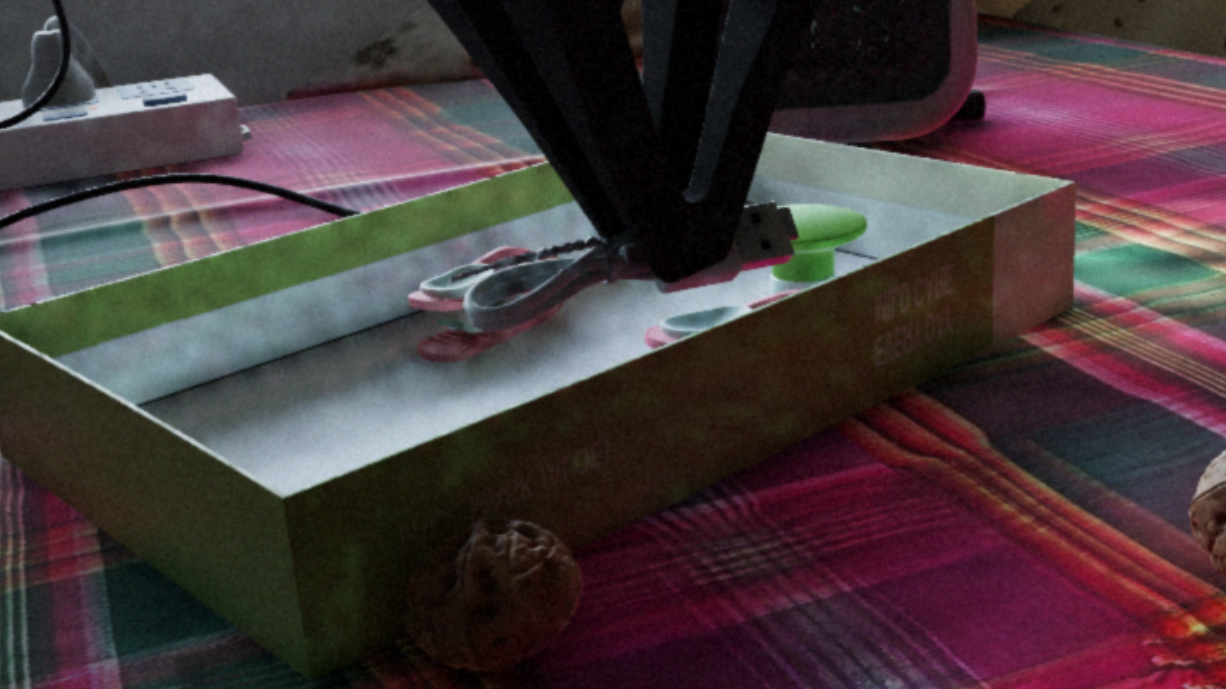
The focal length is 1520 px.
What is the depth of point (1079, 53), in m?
0.777
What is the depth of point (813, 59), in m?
0.602
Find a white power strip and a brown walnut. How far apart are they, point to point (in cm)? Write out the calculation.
White power strip: pixel (71, 148), depth ≈ 66.6 cm
Brown walnut: pixel (491, 609), depth ≈ 26.5 cm
Offset in the image plane ≈ 24.3 cm
Depth offset = 66.6 - 26.5 = 40.1 cm
Straight-line distance = √(offset in the image plane² + depth offset²) = √(24.3² + 40.1²) = 46.9 cm
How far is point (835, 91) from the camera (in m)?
0.600
